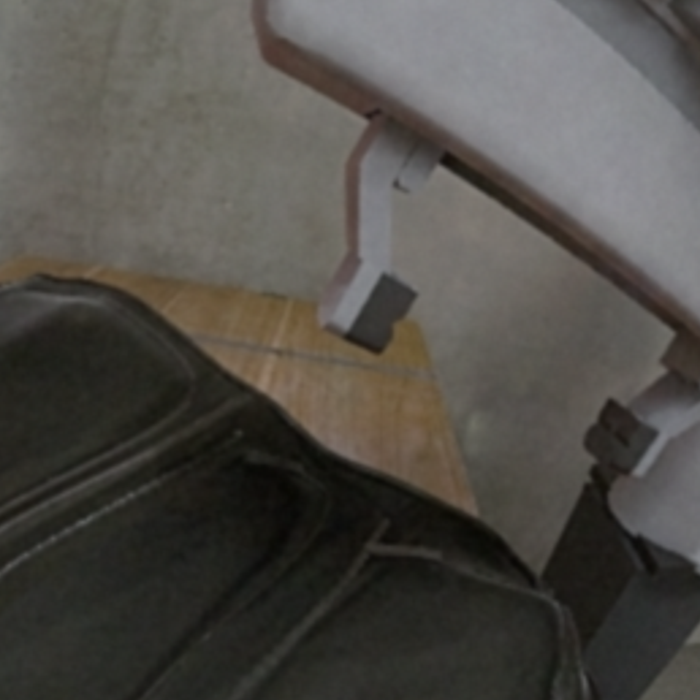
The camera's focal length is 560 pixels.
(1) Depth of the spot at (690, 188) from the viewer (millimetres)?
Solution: 112
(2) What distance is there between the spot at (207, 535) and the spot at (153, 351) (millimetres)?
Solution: 109
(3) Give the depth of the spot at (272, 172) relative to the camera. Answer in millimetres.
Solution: 859
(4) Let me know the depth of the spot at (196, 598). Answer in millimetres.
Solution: 183
